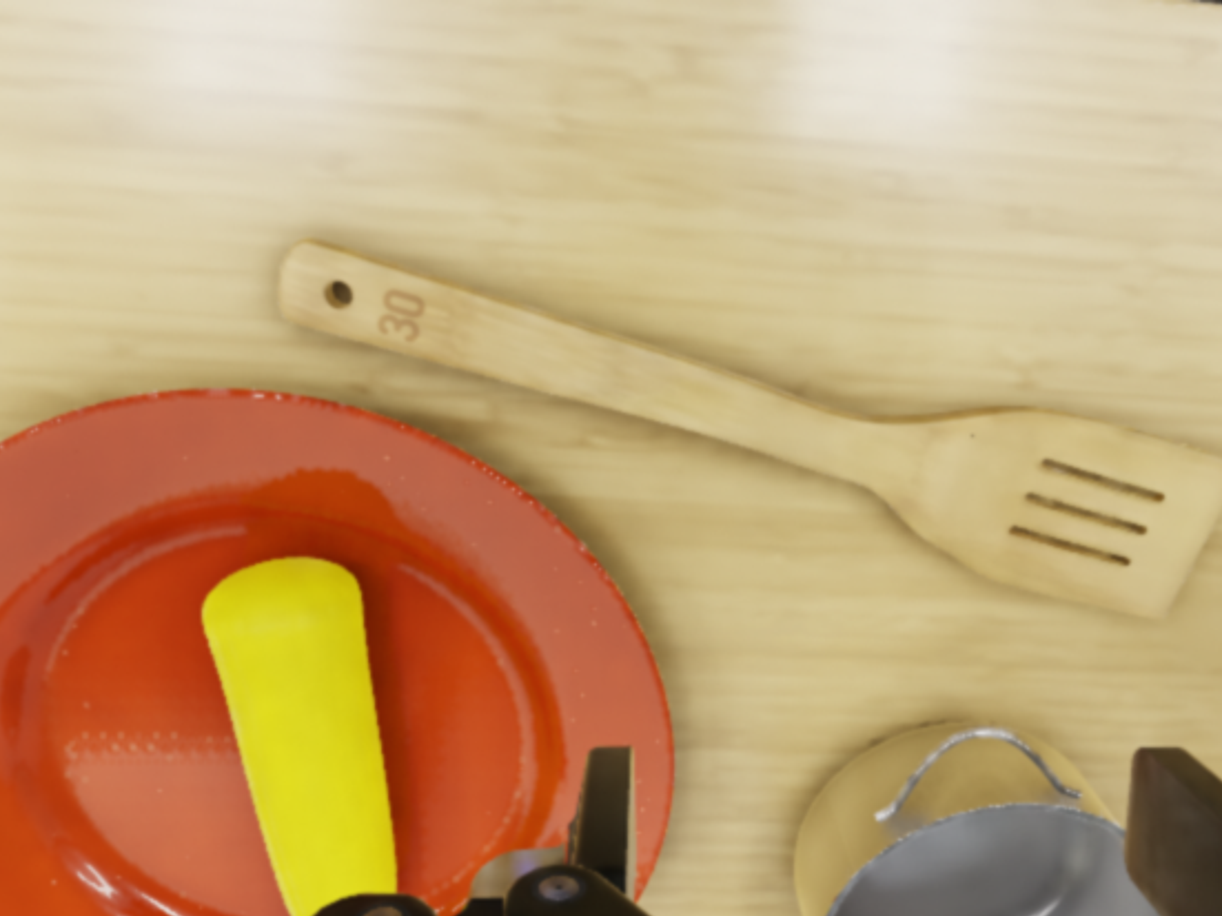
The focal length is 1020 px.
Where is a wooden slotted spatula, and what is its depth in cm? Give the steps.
Pixel: (941, 491)
Edges: (355, 340), (1208, 538)
Apparent size = √((1208 - 355)² + (538 - 340)²) = 876 px
Actual size ≈ 27.7 cm
Depth = focal length × actual size / apparent size = 1020 × 27.7 / 876 = 32.3 cm
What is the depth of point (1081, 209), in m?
0.30
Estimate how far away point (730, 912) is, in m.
0.39
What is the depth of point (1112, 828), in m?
0.32
